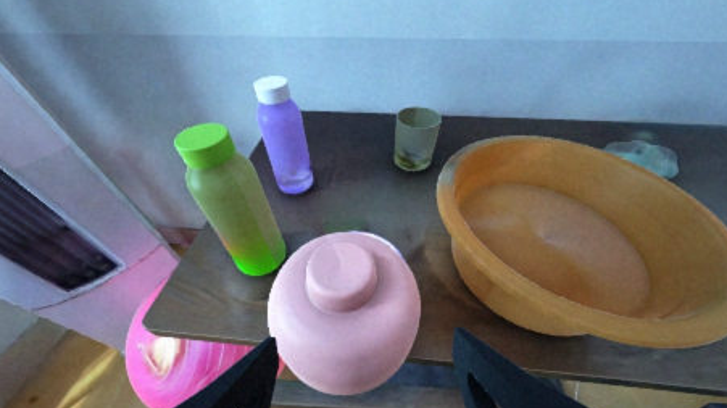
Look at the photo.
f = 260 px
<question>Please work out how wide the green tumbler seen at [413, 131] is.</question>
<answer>roughly 0.078 m</answer>
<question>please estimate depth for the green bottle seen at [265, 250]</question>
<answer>The camera is 0.347 m from the green bottle seen at [265, 250].</answer>
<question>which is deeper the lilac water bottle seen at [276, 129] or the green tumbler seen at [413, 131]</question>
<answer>The green tumbler.</answer>
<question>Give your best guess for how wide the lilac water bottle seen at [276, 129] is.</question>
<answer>0.066 m, roughly.</answer>
